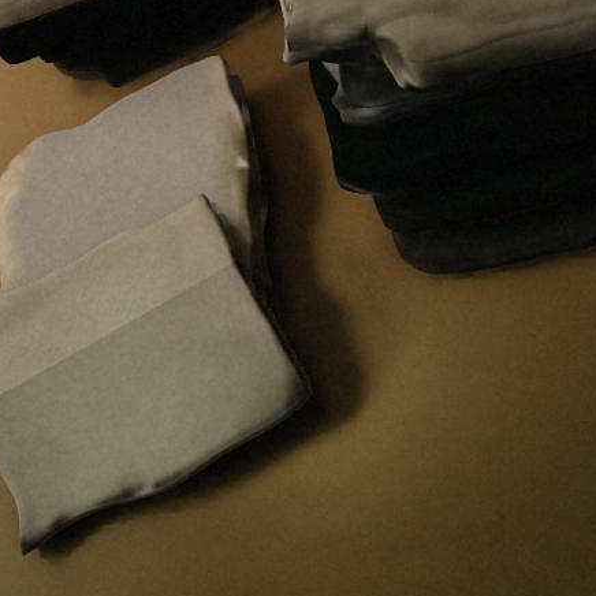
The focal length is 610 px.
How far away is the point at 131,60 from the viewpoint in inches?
17.55

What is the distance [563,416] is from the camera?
284 millimetres

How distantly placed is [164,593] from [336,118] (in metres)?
0.25

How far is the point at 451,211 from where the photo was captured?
30.3cm

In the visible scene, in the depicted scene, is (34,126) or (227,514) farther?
(34,126)

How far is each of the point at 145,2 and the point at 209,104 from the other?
108mm

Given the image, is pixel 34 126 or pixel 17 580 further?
pixel 34 126

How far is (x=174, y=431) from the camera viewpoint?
300 millimetres

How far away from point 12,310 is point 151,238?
0.09 metres

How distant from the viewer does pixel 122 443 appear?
305 millimetres

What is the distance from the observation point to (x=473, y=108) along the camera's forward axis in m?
0.28

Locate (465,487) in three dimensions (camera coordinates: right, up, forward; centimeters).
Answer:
(7.8, -8.8, 28.1)

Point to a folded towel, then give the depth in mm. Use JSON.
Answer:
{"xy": [201, 120], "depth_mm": 367}

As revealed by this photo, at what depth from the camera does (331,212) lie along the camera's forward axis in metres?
0.36

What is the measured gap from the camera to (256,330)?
0.30 m

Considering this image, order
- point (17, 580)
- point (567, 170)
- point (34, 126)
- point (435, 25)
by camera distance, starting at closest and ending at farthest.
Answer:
1. point (435, 25)
2. point (567, 170)
3. point (17, 580)
4. point (34, 126)

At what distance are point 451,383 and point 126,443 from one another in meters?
0.17

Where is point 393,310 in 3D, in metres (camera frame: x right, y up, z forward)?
(0.051, -0.007, 0.326)
